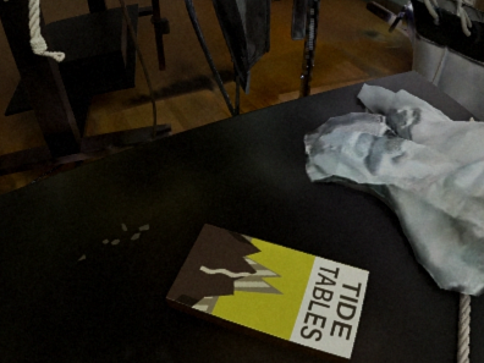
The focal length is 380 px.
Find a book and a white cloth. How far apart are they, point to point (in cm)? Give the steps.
Book: pixel (297, 304), depth ≈ 32.7 cm
White cloth: pixel (460, 231), depth ≈ 33.0 cm
Offset across the image ≈ 18.7 cm
Depth offset = 33.0 - 32.7 = 0.3 cm
Distance = sqrt(offset across the image^2 + depth offset^2) = sqrt(18.7^2 + 0.3^2) = 18.7 cm
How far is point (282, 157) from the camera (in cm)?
47.9
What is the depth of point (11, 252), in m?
0.41
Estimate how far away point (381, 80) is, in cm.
59.6
